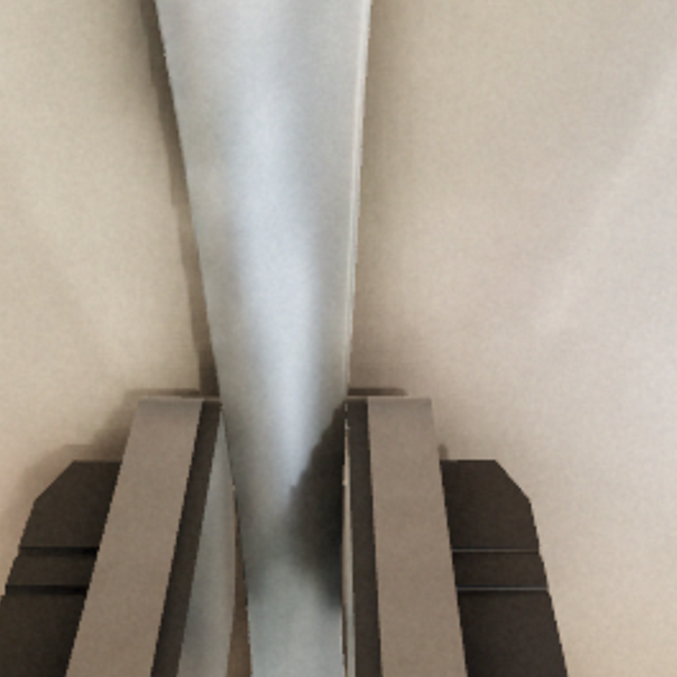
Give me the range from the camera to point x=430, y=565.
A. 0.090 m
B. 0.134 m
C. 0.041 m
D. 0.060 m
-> A.
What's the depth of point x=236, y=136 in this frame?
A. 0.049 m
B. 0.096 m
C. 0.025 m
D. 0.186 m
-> B.
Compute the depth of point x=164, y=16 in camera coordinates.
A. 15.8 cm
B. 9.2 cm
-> B.
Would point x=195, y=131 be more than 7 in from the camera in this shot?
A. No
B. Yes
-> A.
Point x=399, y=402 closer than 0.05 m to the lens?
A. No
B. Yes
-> A.
